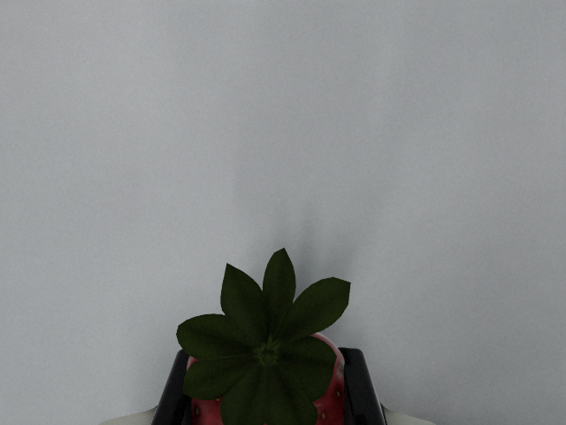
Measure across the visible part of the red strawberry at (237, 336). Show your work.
Actual size: about 3.7 cm
Opposite edges: (176, 336), (324, 336)
Size in the image = 324 - 176 = 148 px
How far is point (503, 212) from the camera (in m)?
0.20
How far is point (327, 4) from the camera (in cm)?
17.6
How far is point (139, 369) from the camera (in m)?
0.21
